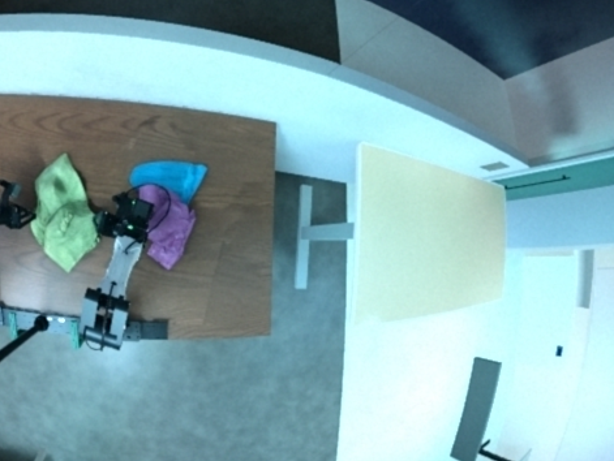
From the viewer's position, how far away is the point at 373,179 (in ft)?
4.292

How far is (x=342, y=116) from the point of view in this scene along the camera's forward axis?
3.502 feet

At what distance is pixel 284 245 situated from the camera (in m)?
1.934

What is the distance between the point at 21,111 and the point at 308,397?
89.24 inches

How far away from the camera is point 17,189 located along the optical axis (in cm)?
59.8

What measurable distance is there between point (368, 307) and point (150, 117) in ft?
3.673

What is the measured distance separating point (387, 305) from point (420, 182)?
0.609 metres

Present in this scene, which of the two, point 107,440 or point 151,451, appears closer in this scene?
point 107,440

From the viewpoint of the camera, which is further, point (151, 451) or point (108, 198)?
point (151, 451)

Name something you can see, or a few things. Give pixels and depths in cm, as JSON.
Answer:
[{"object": "green cloth", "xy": [56, 222], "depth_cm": 70.3}, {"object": "blue cloth", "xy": [171, 175], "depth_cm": 93.9}]

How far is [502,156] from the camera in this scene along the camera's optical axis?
132.8cm

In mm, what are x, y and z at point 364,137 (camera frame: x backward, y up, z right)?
(-1263, 392, 247)

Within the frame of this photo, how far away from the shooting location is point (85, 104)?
31.34 inches

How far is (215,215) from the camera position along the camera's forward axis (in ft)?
3.328

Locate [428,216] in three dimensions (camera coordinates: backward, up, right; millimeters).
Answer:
(-1468, 59, 603)

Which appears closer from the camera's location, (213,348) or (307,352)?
(213,348)

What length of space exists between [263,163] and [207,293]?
50.2 centimetres

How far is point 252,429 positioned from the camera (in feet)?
5.860
